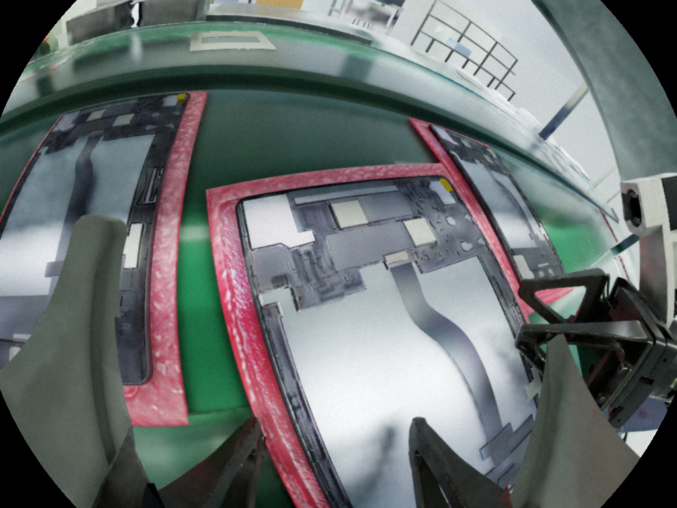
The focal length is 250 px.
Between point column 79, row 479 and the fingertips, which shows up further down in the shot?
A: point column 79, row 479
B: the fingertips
A: point column 79, row 479
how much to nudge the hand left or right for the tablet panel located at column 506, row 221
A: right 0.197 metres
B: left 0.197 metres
A: right 0.197 metres
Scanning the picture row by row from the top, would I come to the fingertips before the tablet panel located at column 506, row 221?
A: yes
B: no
B: no
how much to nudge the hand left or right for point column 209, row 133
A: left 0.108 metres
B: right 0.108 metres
A: left 0.108 metres
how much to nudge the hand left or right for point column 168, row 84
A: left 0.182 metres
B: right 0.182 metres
A: left 0.182 metres
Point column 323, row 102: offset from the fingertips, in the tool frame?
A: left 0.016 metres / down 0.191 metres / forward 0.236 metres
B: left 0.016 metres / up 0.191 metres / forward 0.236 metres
B: left 0.016 metres / up 0.191 metres / forward 0.236 metres
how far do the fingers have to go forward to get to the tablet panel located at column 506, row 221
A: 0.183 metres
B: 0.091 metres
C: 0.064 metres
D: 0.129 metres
A: 0.183 metres
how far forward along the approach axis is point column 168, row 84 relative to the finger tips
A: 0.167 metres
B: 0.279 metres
A: 0.167 metres
